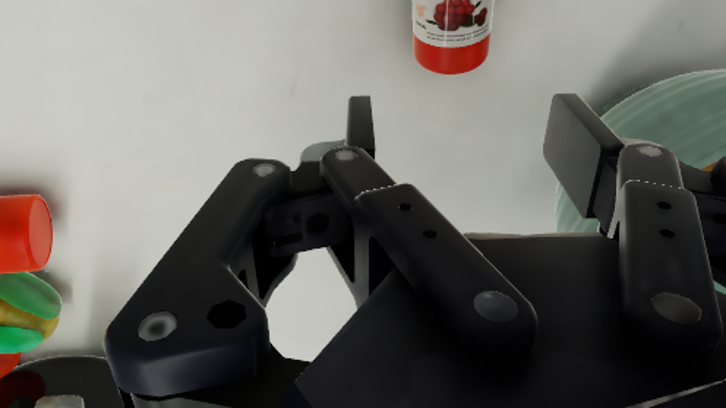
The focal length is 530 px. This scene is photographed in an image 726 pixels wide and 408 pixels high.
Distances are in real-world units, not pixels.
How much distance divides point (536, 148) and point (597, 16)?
0.081m

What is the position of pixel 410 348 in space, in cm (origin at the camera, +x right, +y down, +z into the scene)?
(0.7, 2.1, 7.8)

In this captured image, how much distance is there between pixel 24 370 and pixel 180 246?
0.326 metres

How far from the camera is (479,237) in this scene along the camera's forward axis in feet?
0.333

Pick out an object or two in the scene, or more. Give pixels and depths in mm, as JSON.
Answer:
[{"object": "red bottle", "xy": [461, 29], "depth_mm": 202}]

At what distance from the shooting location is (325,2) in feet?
0.705

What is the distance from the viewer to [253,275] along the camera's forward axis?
107mm

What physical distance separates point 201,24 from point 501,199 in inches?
8.25

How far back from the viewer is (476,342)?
0.073 m

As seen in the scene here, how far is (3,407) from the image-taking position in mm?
326

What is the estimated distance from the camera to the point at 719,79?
0.239m

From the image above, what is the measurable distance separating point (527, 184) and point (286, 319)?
0.627 ft

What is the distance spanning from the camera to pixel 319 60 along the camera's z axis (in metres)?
0.235

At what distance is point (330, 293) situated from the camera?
0.372 meters

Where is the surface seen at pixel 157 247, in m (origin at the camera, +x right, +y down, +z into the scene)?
(-0.119, 0.024, 0.300)
